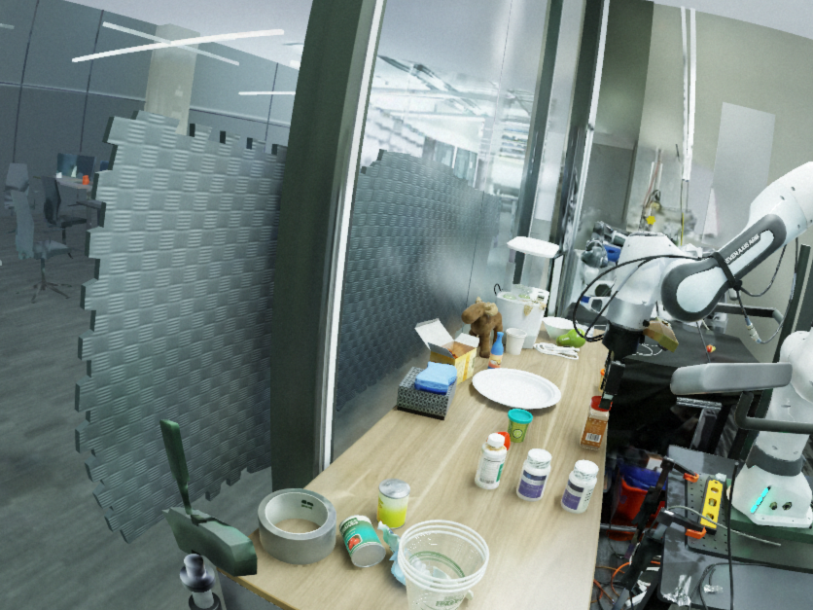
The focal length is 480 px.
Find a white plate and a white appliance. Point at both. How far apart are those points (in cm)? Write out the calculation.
White plate: pixel (497, 390), depth ≈ 112.8 cm
White appliance: pixel (518, 298), depth ≈ 147.6 cm
Offset across the image ≈ 21.5 cm
Depth offset = 147.6 - 112.8 = 34.8 cm
Total distance = √(offset across the image² + depth offset²) = √(21.5² + 34.8²) = 40.9 cm
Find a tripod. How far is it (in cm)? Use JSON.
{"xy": [214, 540], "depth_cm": 40.8}
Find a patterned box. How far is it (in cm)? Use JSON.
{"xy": [440, 405], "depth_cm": 94.3}
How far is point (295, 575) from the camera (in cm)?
47.8
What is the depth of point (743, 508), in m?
0.782
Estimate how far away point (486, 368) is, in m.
1.263
